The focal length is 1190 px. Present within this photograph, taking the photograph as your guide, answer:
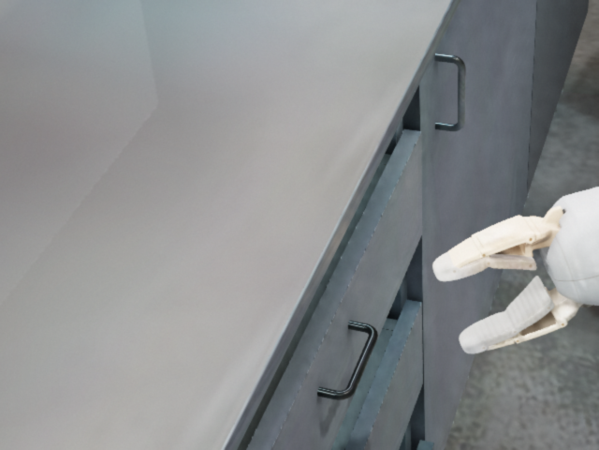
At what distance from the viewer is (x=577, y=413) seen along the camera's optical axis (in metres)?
1.886

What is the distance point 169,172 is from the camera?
3.212 feet

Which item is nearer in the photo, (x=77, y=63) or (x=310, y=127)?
(x=310, y=127)

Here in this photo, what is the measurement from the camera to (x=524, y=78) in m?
1.889

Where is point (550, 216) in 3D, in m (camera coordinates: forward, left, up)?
(0.983, -0.208, 0.007)

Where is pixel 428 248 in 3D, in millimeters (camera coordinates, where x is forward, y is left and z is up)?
(1372, -148, -28)

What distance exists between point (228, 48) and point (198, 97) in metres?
0.089

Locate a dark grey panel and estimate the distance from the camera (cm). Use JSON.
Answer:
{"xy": [547, 87], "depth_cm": 218.5}

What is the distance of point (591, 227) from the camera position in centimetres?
96.3

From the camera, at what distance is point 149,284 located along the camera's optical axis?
86.9 cm

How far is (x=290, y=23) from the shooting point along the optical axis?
116.1 cm

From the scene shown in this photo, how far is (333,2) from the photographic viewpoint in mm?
1190

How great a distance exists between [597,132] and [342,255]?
1535 mm

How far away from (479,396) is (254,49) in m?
0.978

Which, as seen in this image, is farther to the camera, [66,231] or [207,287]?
[66,231]

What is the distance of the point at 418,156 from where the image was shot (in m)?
1.243

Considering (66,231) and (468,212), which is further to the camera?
(468,212)

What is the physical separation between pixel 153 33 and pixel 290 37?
5.43 inches
